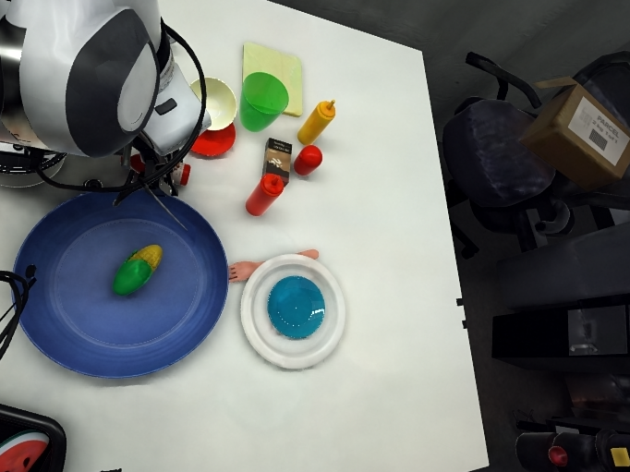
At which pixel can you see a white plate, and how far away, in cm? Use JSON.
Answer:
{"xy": [251, 320], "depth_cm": 54.6}

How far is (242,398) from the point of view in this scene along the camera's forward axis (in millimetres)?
527

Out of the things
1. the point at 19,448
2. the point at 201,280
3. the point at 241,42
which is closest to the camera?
the point at 19,448

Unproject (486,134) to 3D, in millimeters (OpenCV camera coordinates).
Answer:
(483, -285, 1062)

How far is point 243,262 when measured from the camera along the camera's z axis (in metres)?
0.579

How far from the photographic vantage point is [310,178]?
68.4cm

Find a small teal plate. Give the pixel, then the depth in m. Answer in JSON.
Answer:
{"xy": [303, 297], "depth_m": 0.605}

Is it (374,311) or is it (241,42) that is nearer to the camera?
(374,311)

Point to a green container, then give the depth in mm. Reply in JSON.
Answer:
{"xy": [265, 96], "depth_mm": 649}

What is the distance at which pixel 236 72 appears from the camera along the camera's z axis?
683mm

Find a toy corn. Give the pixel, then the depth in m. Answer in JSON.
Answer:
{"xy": [143, 263], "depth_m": 0.478}

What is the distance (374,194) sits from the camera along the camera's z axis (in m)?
0.736

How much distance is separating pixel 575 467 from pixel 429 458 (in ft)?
1.230

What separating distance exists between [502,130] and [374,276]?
2.346 feet

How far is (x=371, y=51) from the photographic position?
0.853 metres

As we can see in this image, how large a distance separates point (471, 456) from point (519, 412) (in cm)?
132.7

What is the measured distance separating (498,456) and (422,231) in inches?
55.59

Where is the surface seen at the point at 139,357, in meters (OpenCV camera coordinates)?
(-0.226, 0.158, 0.479)

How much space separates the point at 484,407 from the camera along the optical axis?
1.653m

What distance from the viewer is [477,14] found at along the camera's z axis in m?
1.192
